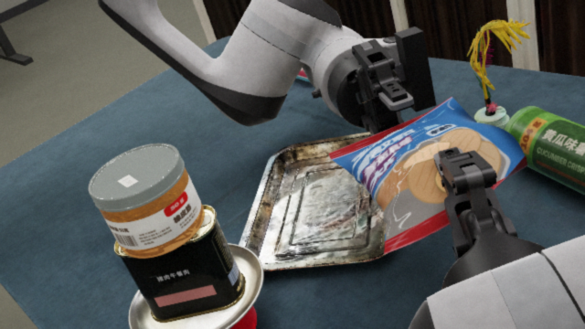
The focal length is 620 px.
1. How far would I have to move to get from the yellow feather ornament at column 490, row 116 to the spot at pixel column 165, row 33 in a straight line? No need to be exact. Write numbers in words.
Forty-two centimetres.
2. Find which of the spot at pixel column 402, row 139 and the yellow feather ornament at column 490, row 116 lies farther from the camera.
The yellow feather ornament at column 490, row 116.
3. Quick check: how far is the spot at pixel column 458, row 38 from the spot at pixel column 188, row 312? No need to be exact. Write numbers in words.
Ninety-five centimetres.
